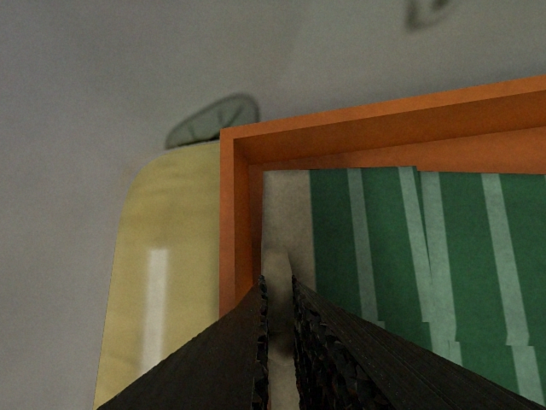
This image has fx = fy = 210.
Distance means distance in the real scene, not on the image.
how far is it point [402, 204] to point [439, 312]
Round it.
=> 2 in
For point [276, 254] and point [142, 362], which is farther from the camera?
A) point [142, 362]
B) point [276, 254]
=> A
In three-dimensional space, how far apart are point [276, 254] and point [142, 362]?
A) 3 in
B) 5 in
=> B
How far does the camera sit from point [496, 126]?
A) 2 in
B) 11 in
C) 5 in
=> C
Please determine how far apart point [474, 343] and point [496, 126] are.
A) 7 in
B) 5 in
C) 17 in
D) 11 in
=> B
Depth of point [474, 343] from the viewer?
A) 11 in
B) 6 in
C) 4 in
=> C
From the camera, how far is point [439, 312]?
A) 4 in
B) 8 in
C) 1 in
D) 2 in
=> A
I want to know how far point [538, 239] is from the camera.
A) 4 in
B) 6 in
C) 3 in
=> A
